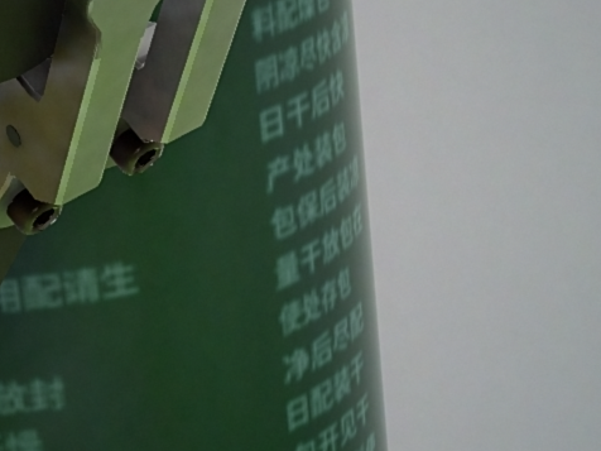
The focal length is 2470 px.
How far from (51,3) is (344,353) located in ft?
0.475

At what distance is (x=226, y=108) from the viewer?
33.5 cm

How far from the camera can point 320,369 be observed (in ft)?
1.177

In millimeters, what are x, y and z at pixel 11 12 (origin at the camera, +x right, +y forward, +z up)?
(-26, 224, 19)

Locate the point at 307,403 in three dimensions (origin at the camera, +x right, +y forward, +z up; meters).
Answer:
(0.001, 0.357, -0.026)

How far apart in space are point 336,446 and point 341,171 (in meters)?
0.041

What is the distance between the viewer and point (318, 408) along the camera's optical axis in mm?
360

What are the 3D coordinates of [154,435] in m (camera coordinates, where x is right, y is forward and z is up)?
(-0.020, 0.342, -0.029)

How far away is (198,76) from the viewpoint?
0.245m

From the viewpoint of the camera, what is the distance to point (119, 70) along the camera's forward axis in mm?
232

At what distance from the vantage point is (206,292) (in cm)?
34.0

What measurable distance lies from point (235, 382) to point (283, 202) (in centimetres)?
2.6

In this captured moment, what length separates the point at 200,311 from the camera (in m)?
0.340

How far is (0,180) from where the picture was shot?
0.255 meters

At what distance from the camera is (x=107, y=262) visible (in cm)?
33.2
